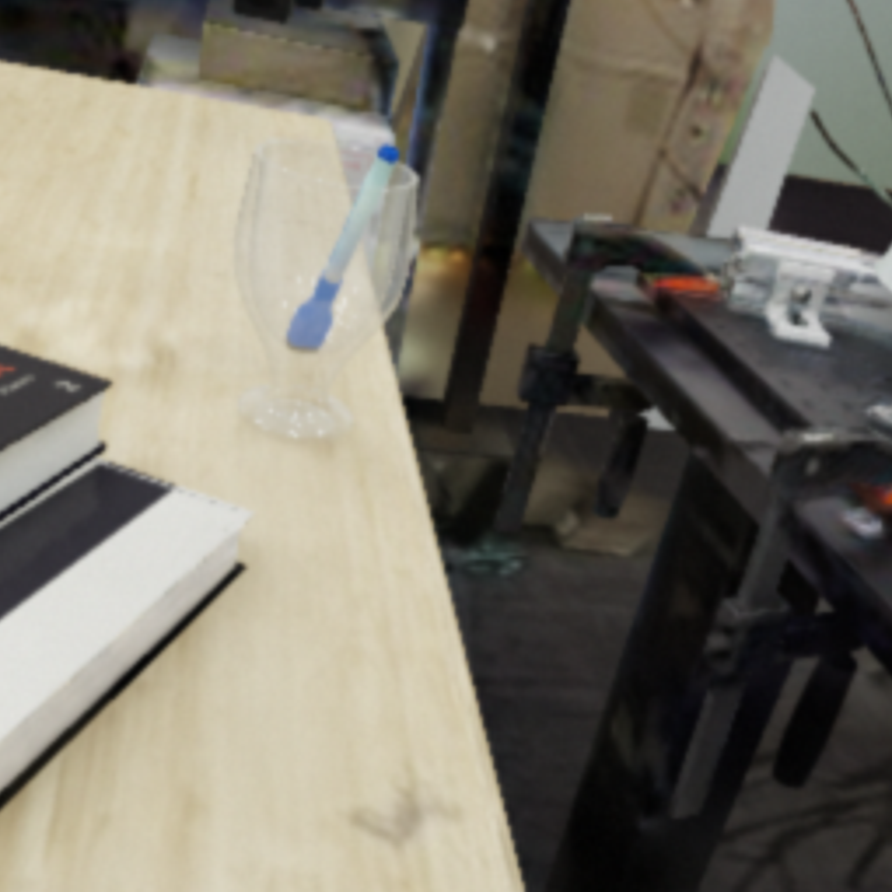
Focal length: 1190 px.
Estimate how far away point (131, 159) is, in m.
0.988
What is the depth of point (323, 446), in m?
0.608
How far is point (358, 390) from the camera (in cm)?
67.6
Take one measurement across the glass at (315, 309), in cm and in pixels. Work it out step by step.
Real size: about 15.1 cm
Edge pixels: (301, 443), (334, 143)
Size in the image = sqrt((334 - 301)^2 + (443 - 143)^2) = 302 px
